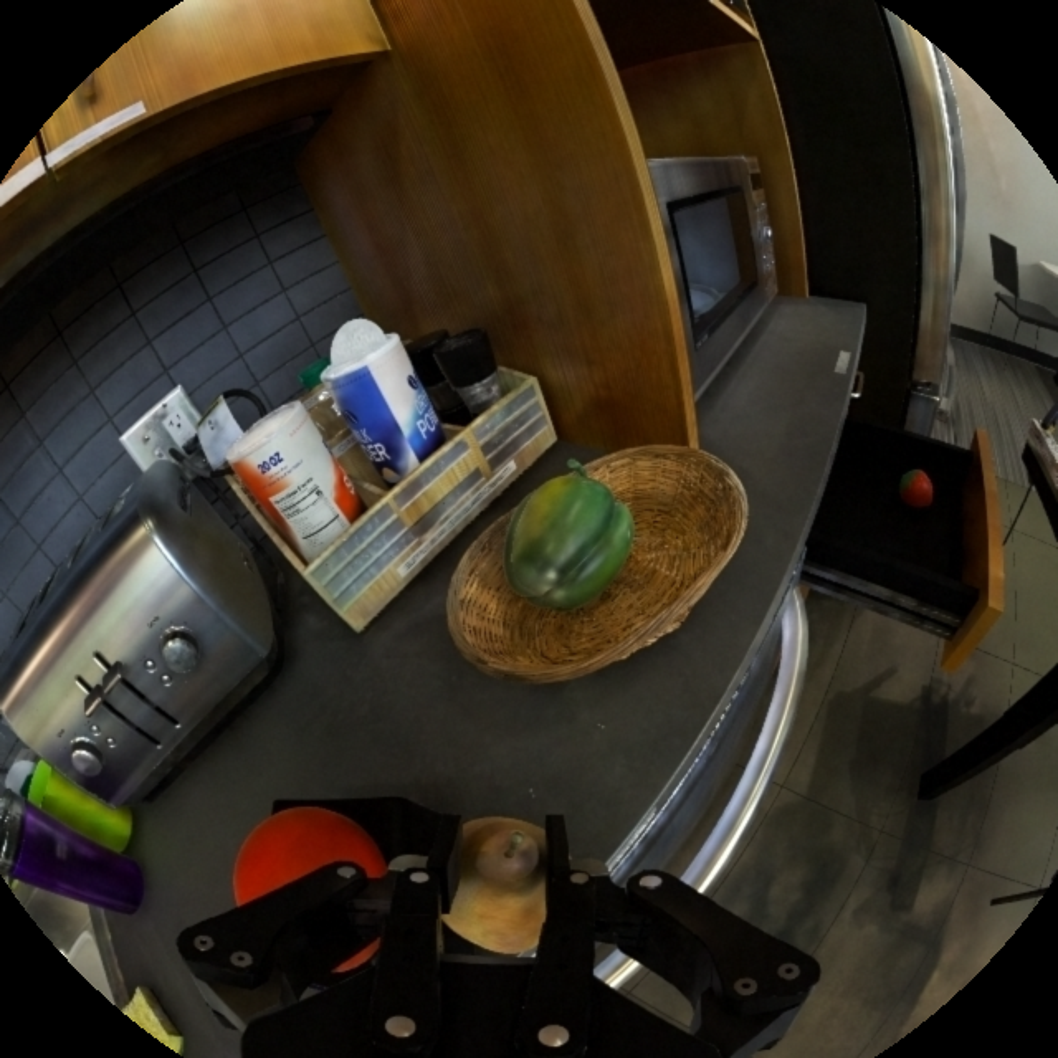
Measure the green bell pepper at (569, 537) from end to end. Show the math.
Actual size ≈ 8.8 cm
Edge pixels: (515, 592), (613, 495)
Size in pixels = √((613 − 515)² + (592 − 495)²) = 138 px
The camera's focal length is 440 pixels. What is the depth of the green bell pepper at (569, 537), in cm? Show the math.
Distance from the camera = focal length × actual size ÷ size in pixels = 440 × 8.8 ÷ 138 = 28.1 cm
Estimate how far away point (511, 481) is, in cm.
45.1
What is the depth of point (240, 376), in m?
0.475
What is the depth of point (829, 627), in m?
1.018
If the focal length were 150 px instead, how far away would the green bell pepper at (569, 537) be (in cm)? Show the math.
Distance from the camera = focal length × actual size ÷ size in pixels = 150 × 8.8 ÷ 138 = 9.6 cm
